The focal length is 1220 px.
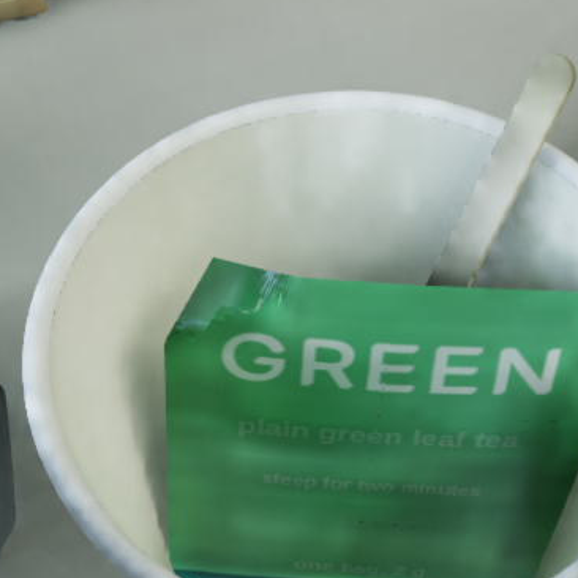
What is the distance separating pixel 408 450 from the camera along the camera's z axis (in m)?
0.182

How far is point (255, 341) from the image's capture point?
0.170m

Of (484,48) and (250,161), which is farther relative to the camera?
(484,48)

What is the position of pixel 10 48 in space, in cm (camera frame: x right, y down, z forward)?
(-8.5, -7.4, 37.3)

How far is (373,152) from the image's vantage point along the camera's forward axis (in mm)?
189

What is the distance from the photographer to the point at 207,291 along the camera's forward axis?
6.81 inches

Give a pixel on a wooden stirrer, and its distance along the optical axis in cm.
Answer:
(502, 195), 17.5 cm

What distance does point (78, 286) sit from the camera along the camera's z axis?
6.61 inches

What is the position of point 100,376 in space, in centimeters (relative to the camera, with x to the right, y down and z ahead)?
(-2.7, 1.2, 17.7)

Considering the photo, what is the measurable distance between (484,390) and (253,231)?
0.155ft

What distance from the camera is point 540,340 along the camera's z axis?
0.167 metres

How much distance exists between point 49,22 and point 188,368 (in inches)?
9.17

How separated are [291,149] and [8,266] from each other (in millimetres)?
148

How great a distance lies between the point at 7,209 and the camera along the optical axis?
330 mm

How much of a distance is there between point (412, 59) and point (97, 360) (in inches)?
8.47

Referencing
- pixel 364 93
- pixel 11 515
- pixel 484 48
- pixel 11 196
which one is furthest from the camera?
pixel 484 48

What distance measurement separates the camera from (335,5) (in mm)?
382

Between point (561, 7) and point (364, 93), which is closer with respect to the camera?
point (364, 93)

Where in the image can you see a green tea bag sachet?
[438,476]
